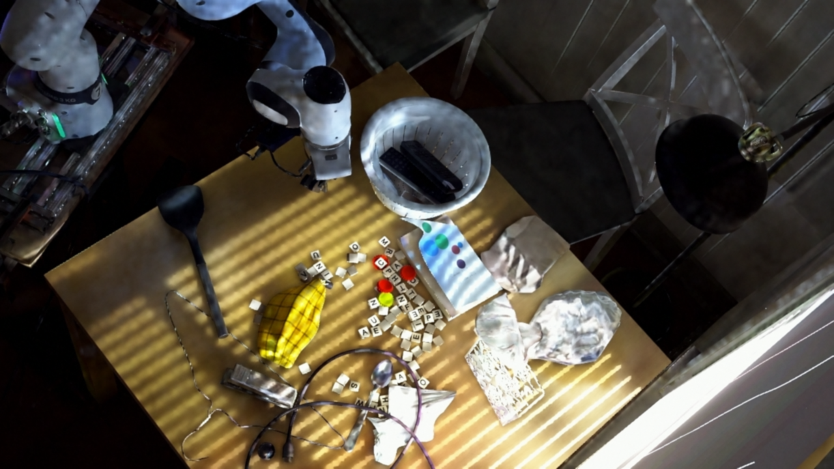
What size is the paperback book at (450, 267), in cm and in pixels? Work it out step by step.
Physical span ≈ 21.2 cm
Edge pixels: (418, 219), (475, 305)
Apparent span = √((475 - 418)² + (305 - 219)²) = 103 px
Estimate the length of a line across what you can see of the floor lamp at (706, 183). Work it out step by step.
Physical span ≈ 19.4 cm
Edge pixels: (656, 144), (750, 217)
Apparent span = √((750 - 656)² + (217 - 144)²) = 119 px
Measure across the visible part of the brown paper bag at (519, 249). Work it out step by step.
Physical span ≈ 12.3 cm
Edge pixels: (502, 233), (544, 274)
Apparent span = √((544 - 502)² + (274 - 233)²) = 59 px
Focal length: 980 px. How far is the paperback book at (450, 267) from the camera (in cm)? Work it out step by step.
Depth = focal length × physical span / apparent span = 980 × 21.2 / 103 = 201.7 cm
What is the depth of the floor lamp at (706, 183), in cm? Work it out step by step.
Depth = focal length × physical span / apparent span = 980 × 19.4 / 119 = 159.8 cm
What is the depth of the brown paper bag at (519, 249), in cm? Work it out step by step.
Depth = focal length × physical span / apparent span = 980 × 12.3 / 59 = 204.3 cm
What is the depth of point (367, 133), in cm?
196.0
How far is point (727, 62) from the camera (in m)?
2.218
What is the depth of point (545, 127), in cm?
255.1
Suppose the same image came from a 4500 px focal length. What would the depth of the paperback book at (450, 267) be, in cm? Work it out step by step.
Depth = focal length × physical span / apparent span = 4500 × 21.2 / 103 = 926.2 cm
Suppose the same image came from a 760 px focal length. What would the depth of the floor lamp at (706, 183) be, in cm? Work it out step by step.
Depth = focal length × physical span / apparent span = 760 × 19.4 / 119 = 123.9 cm
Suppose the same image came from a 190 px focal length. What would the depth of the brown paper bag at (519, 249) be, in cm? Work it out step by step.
Depth = focal length × physical span / apparent span = 190 × 12.3 / 59 = 39.6 cm
